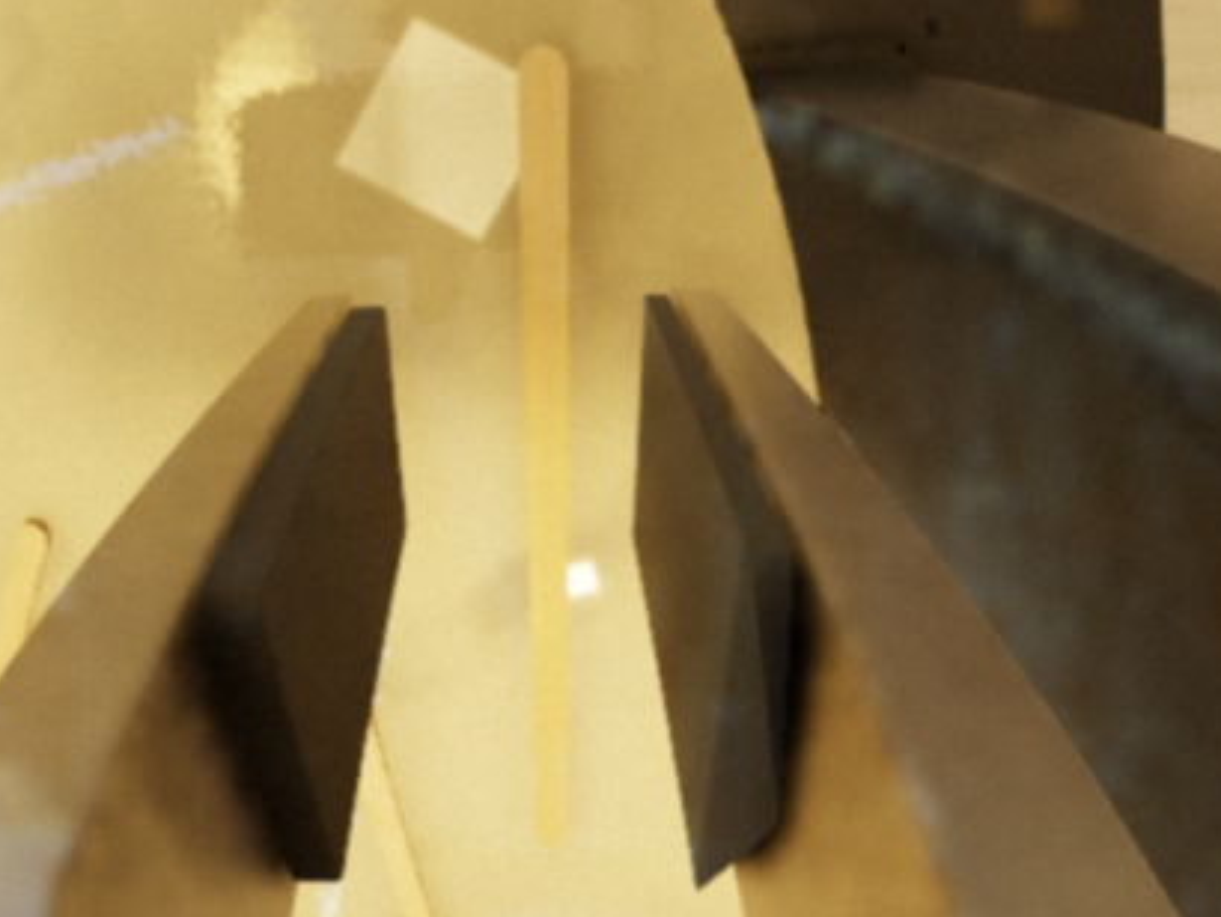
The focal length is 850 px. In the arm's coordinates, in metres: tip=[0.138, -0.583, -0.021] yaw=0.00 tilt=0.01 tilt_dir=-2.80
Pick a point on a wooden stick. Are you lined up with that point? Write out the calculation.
Wooden stick: at (546, 93)
Going straight down, the gripper lands at: (518, 309)
Offset right in the picture: about 0.003 m
Offset up in the picture: about 0.027 m
Picture right, in the arm's axes = (cos(yaw), sin(yaw)) = (cos(0.00), sin(0.00)) = (1.000, 0.000)
Picture up, in the arm's axes = (-sin(yaw), cos(yaw)) = (0.000, 1.000)
Move = offset right * picture right + offset up * picture up = 0.003 * (1.000, 0.000) + 0.027 * (0.000, 1.000) = (0.003, 0.027) m
New position = tip + move = (0.138, -0.583) + (0.003, 0.027) = (0.141, -0.556) m
Length of the move = sqrt(0.003^2 + 0.027^2) = 0.027 m
Lined up (within 0.02 m)? 0.027 >= 0.02, so no
